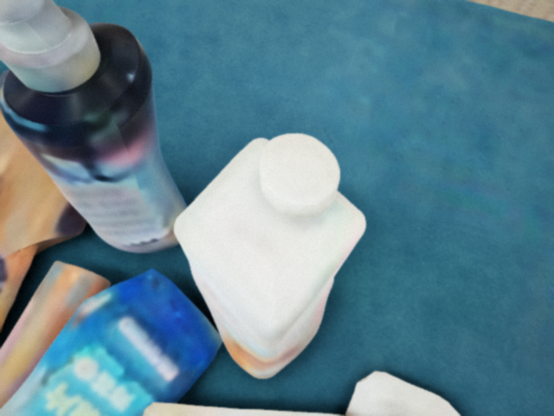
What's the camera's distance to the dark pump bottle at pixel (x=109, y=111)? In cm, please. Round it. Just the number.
14
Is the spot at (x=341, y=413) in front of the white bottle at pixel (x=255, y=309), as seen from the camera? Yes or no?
No.
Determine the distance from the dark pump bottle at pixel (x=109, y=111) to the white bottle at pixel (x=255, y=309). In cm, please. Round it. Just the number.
8
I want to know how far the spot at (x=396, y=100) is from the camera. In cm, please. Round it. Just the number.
28
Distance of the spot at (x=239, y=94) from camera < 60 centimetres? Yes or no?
Yes.
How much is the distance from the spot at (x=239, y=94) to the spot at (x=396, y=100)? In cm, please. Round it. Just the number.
10
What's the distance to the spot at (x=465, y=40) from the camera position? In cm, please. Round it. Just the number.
30
